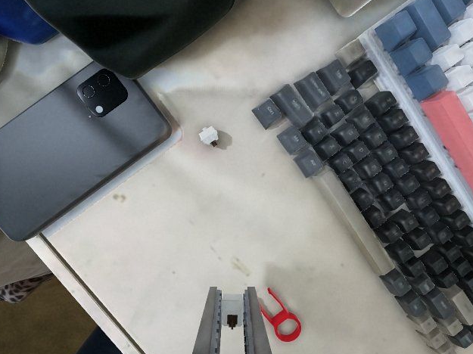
Relative move from jaws to the dark gray phone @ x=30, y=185? Measure in inches. A rough figure will do. Format: JSON Use signs: + is right and down and forward. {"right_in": -7, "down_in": -3, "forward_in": 2}
how far is the black keycap @ x=387, y=125 off the gripper line vertically in the hand cam
Measure in inches. A rough figure will do. Format: JSON Positive means down. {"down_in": -5}
Quick one: lateral offset from the jaws to the black keycap @ x=387, y=125? Measure in inches. A rough figure will do. Format: JSON Positive means right. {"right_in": 6}
Vertically, in the tool's frame, how far is it from the tool tip's line to the white blue keyboard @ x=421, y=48? Measure in inches. A rough figure will do. Format: JSON Count down as positive. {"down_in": -7}
Quick one: is the white blue keyboard leftward of the tool tip? Format: JSON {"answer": false}
